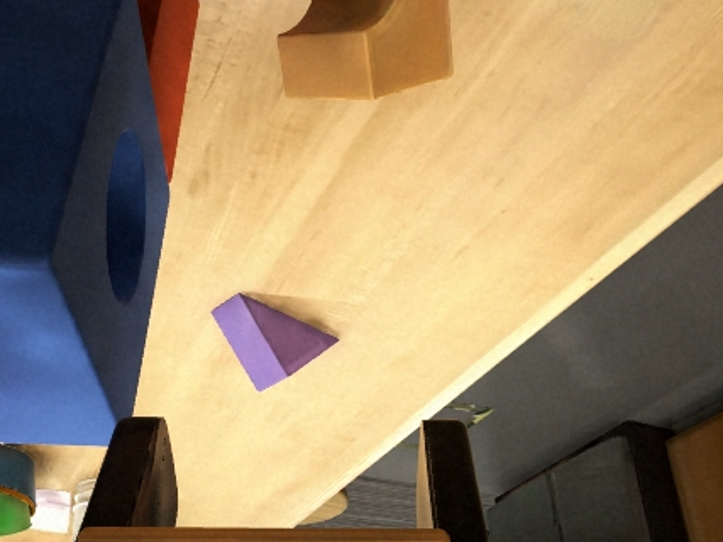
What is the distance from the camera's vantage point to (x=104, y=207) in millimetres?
155

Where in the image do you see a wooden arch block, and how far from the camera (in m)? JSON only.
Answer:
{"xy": [351, 31], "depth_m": 0.224}

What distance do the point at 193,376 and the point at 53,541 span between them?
57.7 cm

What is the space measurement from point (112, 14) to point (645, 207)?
1.468 feet

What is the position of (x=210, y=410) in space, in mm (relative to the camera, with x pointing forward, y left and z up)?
(789, 147, -136)

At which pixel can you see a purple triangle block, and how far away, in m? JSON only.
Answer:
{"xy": [286, 349], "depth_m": 0.626}

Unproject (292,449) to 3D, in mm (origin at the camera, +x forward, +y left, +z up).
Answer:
(871, 75, -192)

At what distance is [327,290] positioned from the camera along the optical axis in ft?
2.020

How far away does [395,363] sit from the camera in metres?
0.712

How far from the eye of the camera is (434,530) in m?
0.080

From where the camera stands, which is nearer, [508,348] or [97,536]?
[97,536]

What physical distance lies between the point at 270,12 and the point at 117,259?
0.251 meters

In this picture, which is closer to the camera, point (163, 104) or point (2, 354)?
point (2, 354)

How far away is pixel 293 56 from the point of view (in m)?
0.242

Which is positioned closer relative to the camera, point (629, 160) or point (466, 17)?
point (466, 17)

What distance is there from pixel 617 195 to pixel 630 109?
0.252 feet

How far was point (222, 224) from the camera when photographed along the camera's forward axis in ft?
1.798

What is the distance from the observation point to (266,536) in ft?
0.260

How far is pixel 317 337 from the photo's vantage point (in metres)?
0.656
